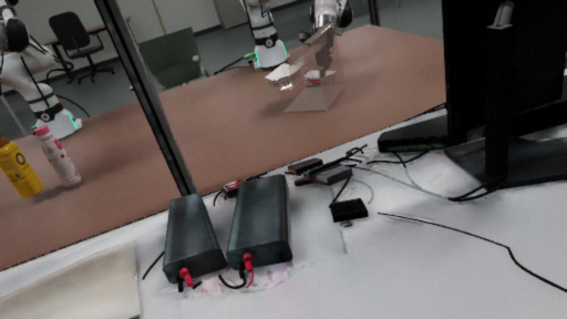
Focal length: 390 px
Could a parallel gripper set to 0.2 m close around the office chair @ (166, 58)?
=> No.
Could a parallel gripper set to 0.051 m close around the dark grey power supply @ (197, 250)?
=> No.
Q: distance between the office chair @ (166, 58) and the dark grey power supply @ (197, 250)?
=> Looks like 2.47 m.
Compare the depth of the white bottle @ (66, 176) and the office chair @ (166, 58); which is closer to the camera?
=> Looks like the white bottle.
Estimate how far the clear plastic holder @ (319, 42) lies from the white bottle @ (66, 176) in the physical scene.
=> Around 0.93 m.
